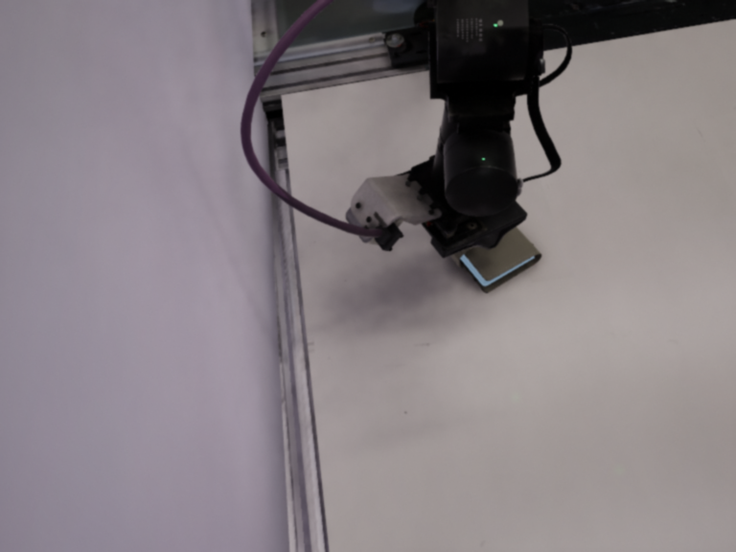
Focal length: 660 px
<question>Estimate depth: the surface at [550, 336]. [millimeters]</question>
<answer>Around 704 mm.</answer>
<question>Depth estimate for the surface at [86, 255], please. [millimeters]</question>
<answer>Around 287 mm.</answer>
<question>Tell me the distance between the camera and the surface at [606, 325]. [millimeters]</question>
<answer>Around 706 mm.</answer>
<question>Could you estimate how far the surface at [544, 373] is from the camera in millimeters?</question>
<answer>Around 684 mm.</answer>
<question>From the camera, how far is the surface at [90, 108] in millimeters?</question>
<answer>Around 315 mm.</answer>
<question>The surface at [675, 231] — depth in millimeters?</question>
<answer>Around 759 mm.</answer>
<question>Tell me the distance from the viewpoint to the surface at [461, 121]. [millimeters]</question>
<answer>Around 514 mm.</answer>
